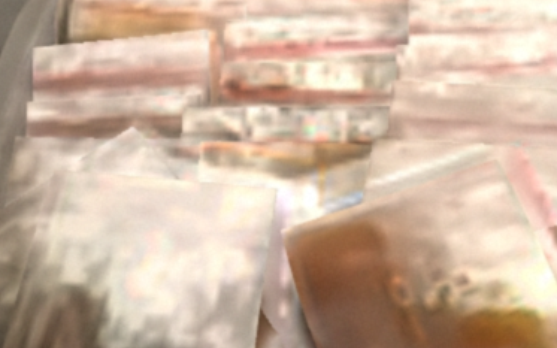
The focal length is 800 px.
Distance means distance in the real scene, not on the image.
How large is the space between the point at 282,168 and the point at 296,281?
0.042 meters

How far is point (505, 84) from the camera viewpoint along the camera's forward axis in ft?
0.920

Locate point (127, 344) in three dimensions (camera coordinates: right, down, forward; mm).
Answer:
(-46, 52, 256)

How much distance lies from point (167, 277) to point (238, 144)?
0.167 ft

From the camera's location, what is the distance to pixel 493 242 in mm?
249

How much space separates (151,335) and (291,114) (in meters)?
0.090

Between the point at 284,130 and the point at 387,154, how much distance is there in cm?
4.0

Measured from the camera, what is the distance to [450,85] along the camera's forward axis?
27.6 cm

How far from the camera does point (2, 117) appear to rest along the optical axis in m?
0.298

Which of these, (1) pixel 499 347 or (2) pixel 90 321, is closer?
(1) pixel 499 347

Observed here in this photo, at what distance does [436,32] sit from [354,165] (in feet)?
0.190

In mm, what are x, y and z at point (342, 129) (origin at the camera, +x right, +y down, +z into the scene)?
(23, -16, 287)

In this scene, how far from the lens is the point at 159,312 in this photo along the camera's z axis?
0.851 feet

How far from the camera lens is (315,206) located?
273 mm

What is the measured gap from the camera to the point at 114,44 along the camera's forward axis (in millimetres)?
308

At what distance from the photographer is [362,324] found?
246 millimetres

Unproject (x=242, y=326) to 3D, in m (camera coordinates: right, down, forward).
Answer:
(-0.011, 0.048, 0.255)

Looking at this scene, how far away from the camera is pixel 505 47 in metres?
0.281

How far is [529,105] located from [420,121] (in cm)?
3.9
